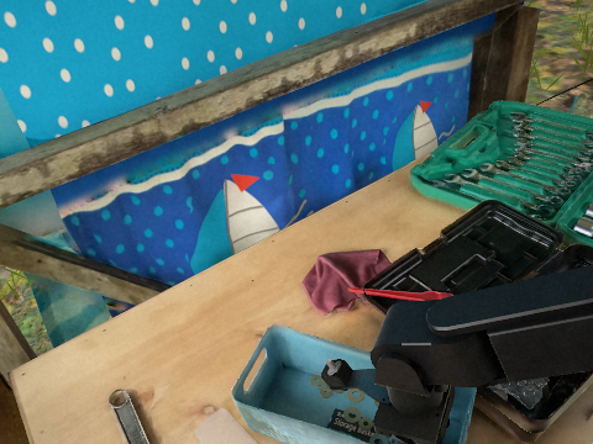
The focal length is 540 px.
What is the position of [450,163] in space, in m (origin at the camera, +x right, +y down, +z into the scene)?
(0.312, -0.119, 1.120)

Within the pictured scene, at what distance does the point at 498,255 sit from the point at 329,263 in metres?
0.263

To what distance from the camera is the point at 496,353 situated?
0.473 m

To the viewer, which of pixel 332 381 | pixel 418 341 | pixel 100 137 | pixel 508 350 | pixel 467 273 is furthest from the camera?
pixel 467 273

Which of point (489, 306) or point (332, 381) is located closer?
point (489, 306)

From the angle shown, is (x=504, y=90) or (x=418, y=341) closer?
(x=418, y=341)

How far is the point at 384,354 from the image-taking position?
0.523m

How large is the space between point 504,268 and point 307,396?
351 millimetres

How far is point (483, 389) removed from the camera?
25.83 inches

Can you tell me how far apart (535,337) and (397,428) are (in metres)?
0.184

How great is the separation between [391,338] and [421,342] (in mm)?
33

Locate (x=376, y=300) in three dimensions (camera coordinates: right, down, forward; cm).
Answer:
(11.6, 11.4, 79.9)

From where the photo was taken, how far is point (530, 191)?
1.016m

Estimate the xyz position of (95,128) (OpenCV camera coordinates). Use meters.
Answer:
(-0.291, -0.135, 0.780)

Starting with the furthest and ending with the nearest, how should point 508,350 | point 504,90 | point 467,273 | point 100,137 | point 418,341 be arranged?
point 504,90, point 467,273, point 100,137, point 418,341, point 508,350

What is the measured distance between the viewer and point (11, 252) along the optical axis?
2.823 feet

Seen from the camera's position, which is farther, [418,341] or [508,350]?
[418,341]

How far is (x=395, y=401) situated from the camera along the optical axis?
0.569 meters

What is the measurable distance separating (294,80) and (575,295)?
59.3 cm

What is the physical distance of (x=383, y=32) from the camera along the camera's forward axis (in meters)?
0.969

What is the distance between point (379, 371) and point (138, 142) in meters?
0.488

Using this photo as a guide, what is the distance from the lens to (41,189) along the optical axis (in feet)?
2.449

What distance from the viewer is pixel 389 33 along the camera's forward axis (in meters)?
0.977
